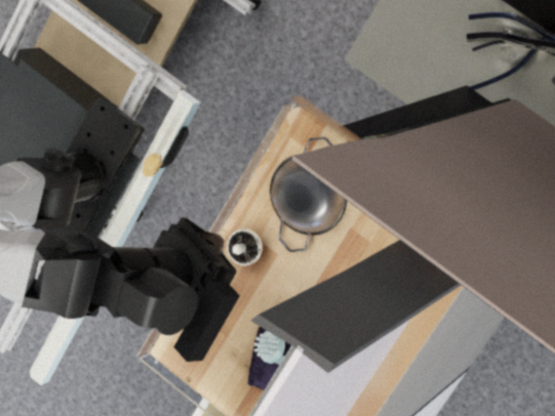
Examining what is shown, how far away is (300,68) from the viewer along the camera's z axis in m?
2.337

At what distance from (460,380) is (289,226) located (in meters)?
0.691

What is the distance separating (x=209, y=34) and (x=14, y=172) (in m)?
0.817

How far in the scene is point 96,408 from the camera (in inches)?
102.89

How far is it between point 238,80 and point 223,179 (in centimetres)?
17.5

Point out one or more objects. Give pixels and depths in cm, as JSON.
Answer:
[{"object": "white mushroom", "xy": [242, 246], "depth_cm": 171.3}, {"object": "silver metal pan", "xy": [317, 205], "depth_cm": 166.8}]

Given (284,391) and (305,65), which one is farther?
(305,65)

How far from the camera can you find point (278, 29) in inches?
92.25

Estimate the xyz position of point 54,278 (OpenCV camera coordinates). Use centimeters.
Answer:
(-22.6, 7.1, 143.3)

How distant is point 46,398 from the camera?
265.9 cm

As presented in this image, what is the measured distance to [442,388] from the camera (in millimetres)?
2150

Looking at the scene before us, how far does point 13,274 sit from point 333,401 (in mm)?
393

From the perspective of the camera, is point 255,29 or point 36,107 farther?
point 255,29

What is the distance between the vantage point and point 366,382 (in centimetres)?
169.5

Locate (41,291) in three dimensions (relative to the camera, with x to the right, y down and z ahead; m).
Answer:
(-0.241, 0.085, 1.438)

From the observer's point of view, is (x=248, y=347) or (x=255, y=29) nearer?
(x=248, y=347)

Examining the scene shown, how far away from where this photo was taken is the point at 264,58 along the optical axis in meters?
2.362

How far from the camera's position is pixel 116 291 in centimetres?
145.5
